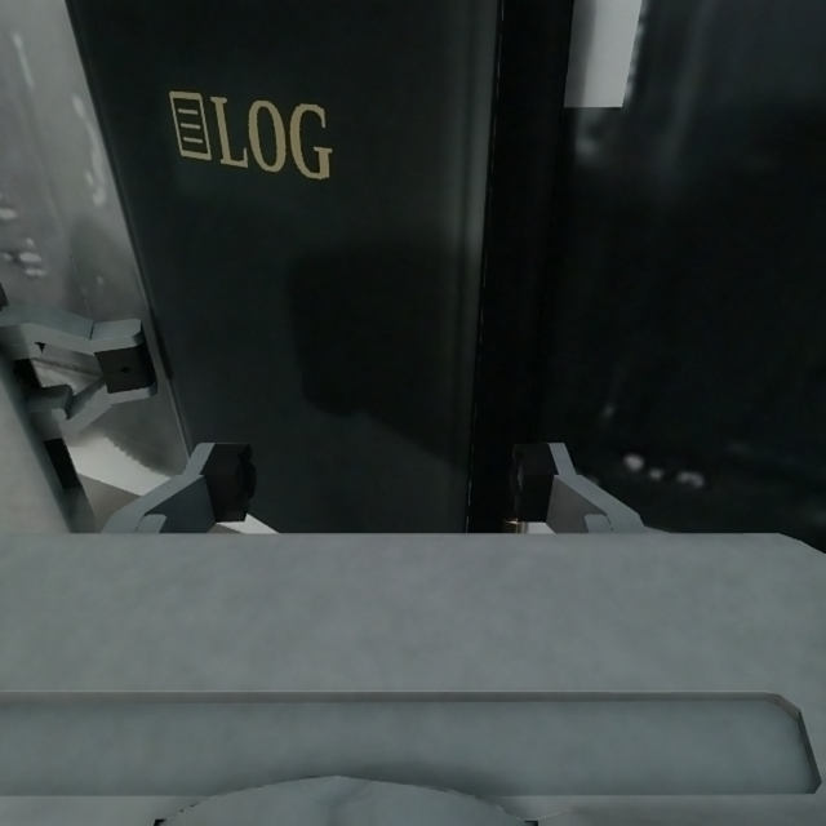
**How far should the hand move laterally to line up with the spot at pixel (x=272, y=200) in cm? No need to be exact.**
left 3cm

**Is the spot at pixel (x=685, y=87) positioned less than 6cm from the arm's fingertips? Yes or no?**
no

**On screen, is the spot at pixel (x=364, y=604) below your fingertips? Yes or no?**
yes

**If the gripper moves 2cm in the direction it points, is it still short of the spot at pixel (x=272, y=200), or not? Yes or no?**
yes

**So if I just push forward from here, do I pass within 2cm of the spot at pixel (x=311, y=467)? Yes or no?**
no

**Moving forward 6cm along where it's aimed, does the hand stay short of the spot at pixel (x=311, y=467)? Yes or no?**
no

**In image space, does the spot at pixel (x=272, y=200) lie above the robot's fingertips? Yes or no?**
yes

